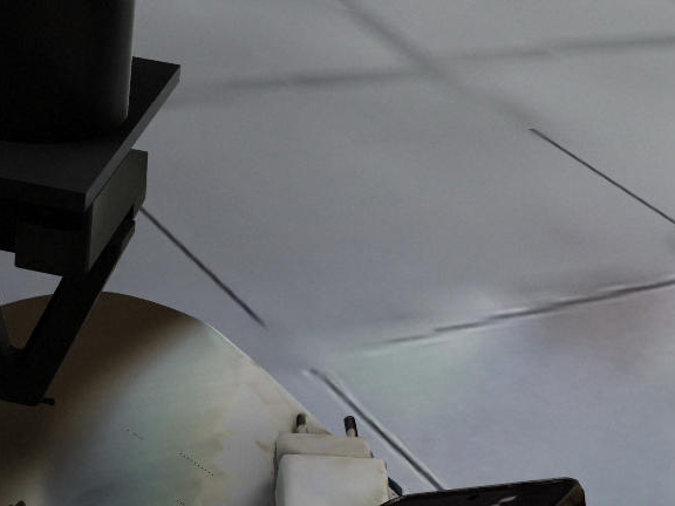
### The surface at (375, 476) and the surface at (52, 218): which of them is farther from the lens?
The surface at (375, 476) is further away.

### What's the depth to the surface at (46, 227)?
Its depth is about 48.1 cm.

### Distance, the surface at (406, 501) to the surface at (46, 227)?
I get 15.5 cm.

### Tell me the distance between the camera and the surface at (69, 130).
Close to 49.7 cm.

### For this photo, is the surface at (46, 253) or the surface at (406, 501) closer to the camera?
the surface at (46, 253)

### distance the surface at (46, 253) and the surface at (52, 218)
Approximately 1.0 cm.

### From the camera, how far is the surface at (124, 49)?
The camera is 50.3 cm from the surface at (124, 49).

